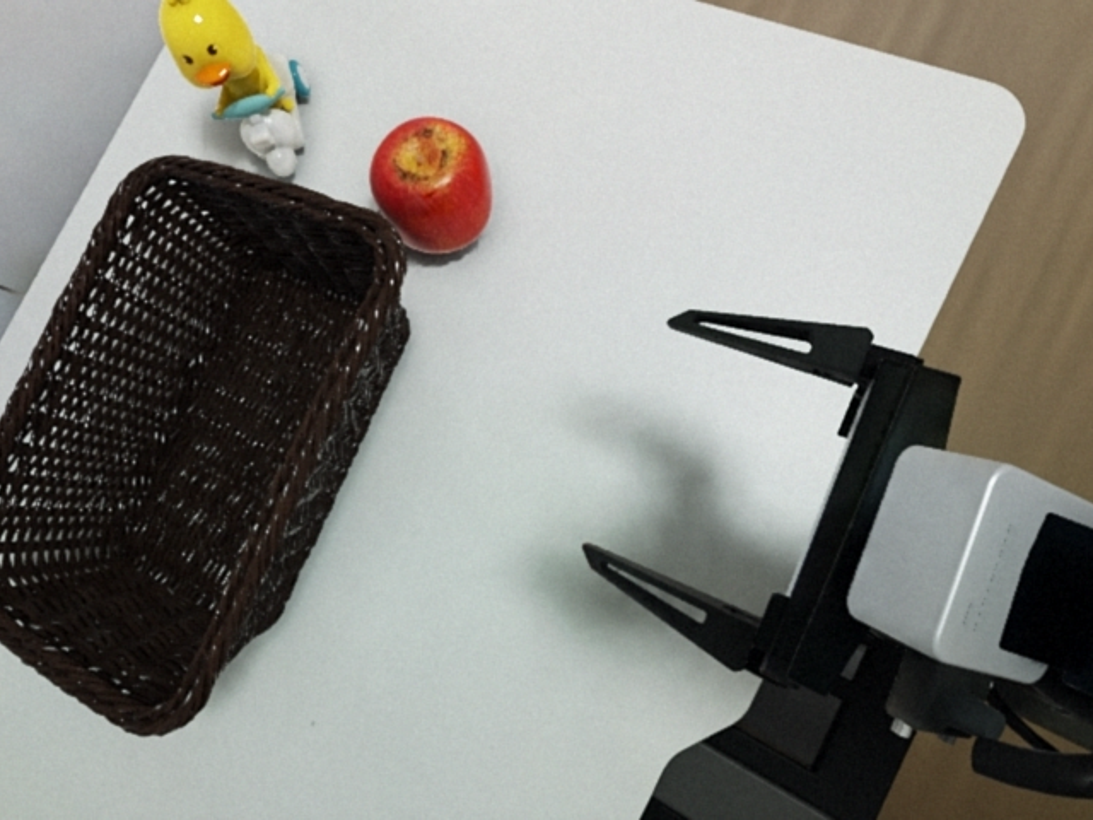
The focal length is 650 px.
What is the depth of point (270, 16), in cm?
51.0
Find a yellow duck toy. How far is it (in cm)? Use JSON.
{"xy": [257, 77], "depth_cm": 43.8}
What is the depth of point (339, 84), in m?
0.485
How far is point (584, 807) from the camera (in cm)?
36.9
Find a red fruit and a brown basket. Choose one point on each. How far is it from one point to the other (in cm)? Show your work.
Red fruit: pixel (424, 185), depth ≈ 38.0 cm
Brown basket: pixel (267, 221), depth ≈ 39.3 cm
Difference across the image ≈ 9.8 cm
Depth difference = 39.3 - 38.0 = 1.3 cm
Straight-line distance = sqrt(difference across the image^2 + depth difference^2) = sqrt(9.8^2 + 1.3^2) = 9.9 cm
